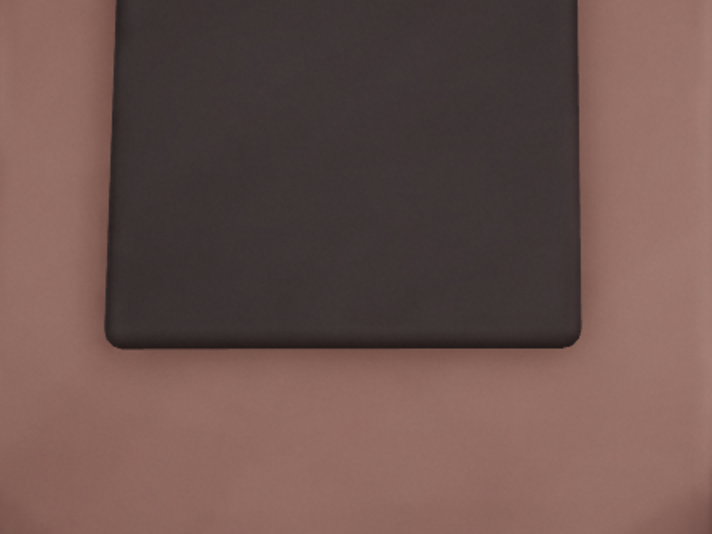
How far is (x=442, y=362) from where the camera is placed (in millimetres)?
134

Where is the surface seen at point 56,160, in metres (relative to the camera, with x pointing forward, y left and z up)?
(0.139, 0.029, 0.010)

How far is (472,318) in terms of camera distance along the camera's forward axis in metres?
0.133

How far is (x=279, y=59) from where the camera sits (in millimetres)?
138

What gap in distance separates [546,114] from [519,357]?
2.4cm

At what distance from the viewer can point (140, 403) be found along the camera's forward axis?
0.135 m

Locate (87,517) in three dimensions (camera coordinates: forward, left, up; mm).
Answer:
(134, 25, -23)

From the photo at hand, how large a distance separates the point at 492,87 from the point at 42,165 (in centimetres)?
4.4

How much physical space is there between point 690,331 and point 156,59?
0.058 metres

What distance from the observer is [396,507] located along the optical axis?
0.435 feet

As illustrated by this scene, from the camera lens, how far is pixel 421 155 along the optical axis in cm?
13.5

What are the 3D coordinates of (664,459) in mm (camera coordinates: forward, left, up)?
(131, -29, -18)

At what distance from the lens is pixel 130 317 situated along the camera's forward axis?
135 mm

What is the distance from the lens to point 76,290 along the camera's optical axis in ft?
0.451

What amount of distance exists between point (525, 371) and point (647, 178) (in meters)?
0.022

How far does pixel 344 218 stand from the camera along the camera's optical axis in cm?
13.5
